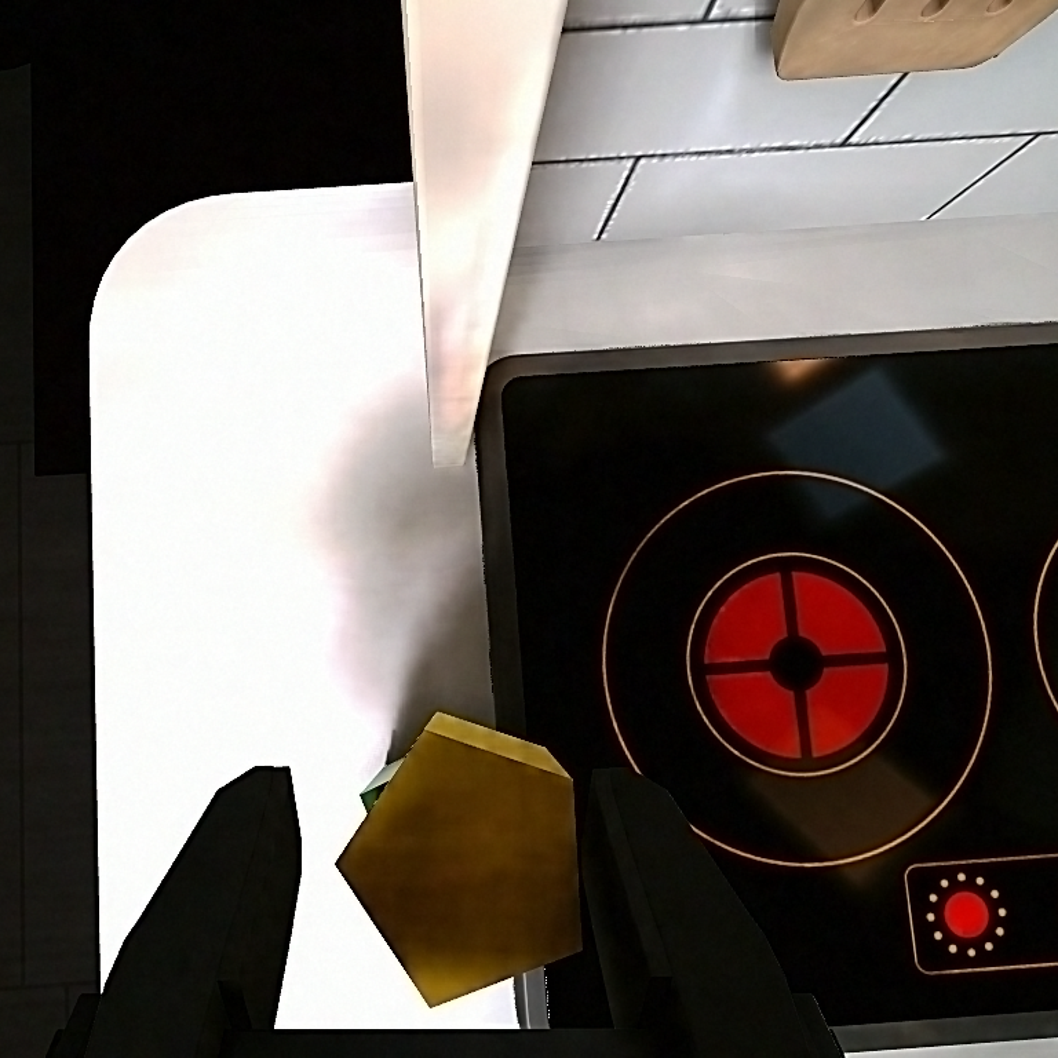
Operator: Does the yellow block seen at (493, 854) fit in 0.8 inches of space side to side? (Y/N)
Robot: N
